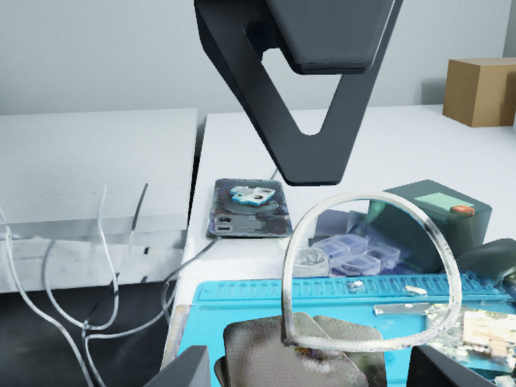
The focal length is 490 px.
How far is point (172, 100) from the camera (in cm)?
99.9
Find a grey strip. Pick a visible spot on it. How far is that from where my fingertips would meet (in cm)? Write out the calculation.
Where the fingertips would meet: at (308, 375), depth ≈ 8.4 cm
Grey strip: at (381, 311), depth ≈ 26.8 cm
Ahead = object depth - fingertip depth = 26.8 - 8.4 = 18.4 cm
Right of the fingertips ≈ 5.3 cm
Down from the fingertips ≈ 1.6 cm
Total distance = sqrt(ahead^2 + right^2 + down^2) = sqrt(18.4^2 + 5.3^2 + 1.6^2) = 19.2 cm
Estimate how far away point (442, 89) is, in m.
1.05
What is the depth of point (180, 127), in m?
0.84
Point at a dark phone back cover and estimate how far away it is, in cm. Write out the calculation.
Position in the image: (245, 225)
Opposite edges: (211, 207), (287, 209)
Apparent span = sqrt((287 - 211)^2 + (209 - 207)^2) = 76 px
Actual span ≈ 7.6 cm
Distance = focal length * actual span / apparent span = 490 * 7.6 / 76 = 49.0 cm
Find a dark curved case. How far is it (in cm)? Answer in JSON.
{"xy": [479, 265], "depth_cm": 30.1}
